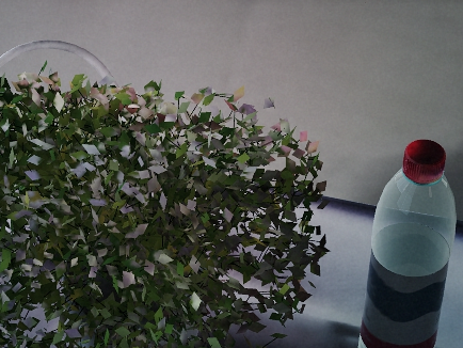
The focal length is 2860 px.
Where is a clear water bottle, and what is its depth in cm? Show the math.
Pixel: (413, 256)
Edge pixels: (368, 273), (445, 283)
Span in pixels = √((445 − 368)² + (283 − 273)²) = 78 px
Physical span ≈ 6.1 cm
Depth = focal length × physical span / span in pixels = 2860 × 6.1 / 78 = 223.7 cm
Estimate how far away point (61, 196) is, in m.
2.13
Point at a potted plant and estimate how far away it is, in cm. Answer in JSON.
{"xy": [123, 280], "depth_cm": 208.3}
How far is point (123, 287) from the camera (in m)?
2.13
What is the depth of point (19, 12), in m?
3.72
